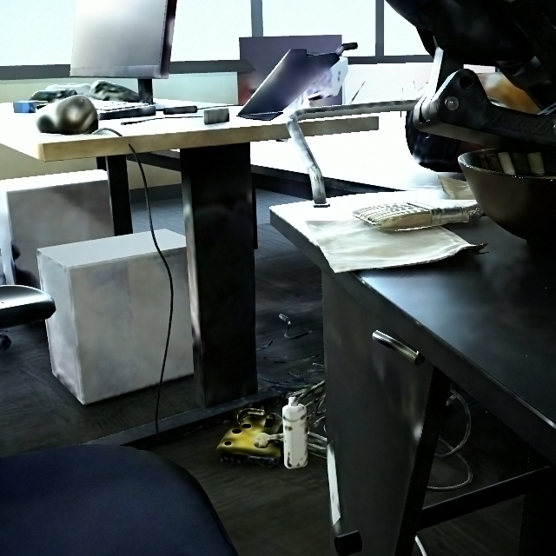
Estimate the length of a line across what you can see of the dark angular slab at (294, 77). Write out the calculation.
Real size ≈ 8.8 cm
Endpoints: (280, 60), (305, 89)
Size in the image = √((305 - 280)² + (89 - 60)²) = 38 px
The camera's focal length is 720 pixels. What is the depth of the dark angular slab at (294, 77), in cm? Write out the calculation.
Distance = focal length × real size / size in the image = 720 × 8.8 / 38 = 166.7 cm
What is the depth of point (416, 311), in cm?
39.7
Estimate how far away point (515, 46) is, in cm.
29.2
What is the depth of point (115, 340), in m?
1.884
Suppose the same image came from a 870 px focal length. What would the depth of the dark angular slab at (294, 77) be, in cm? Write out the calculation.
Distance = focal length × real size / size in the image = 870 × 8.8 / 38 = 201.5 cm
